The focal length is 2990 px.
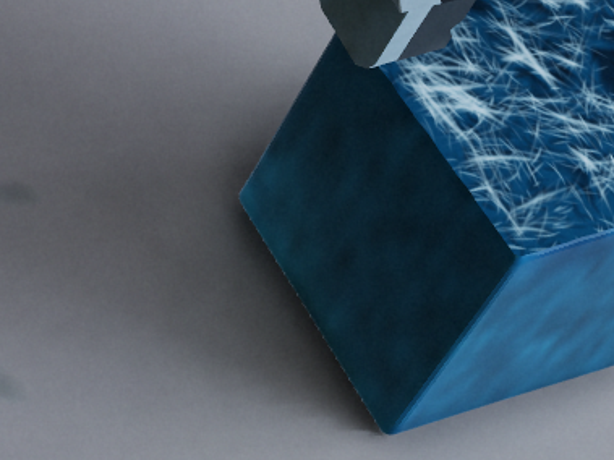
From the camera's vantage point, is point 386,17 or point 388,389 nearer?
point 386,17

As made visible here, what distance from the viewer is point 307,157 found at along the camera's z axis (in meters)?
0.529

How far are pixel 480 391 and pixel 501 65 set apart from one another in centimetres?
6.1

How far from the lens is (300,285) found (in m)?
0.542

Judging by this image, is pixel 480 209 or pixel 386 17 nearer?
pixel 386 17

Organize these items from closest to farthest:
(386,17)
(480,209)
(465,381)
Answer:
(386,17)
(480,209)
(465,381)

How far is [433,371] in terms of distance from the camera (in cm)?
51.8

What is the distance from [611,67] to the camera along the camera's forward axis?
523 millimetres

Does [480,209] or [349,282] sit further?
[349,282]

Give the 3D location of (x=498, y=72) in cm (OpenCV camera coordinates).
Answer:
(3.3, -2.7, 51.3)

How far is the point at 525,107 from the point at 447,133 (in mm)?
17

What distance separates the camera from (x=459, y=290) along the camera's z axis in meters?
0.506

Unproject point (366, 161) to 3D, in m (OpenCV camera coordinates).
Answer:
(0.010, -0.012, 0.515)

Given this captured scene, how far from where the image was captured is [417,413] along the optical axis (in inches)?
20.86

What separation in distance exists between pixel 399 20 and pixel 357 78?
5.7cm

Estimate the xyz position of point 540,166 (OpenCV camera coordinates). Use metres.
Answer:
(0.039, -0.011, 0.505)

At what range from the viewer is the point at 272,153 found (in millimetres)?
537

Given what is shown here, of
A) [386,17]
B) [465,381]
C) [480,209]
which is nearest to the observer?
[386,17]

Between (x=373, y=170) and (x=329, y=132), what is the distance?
0.040 ft

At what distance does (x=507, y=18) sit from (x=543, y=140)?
0.025 meters

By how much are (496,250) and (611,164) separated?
0.030 metres

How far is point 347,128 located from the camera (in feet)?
1.697

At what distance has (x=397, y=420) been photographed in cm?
53.0
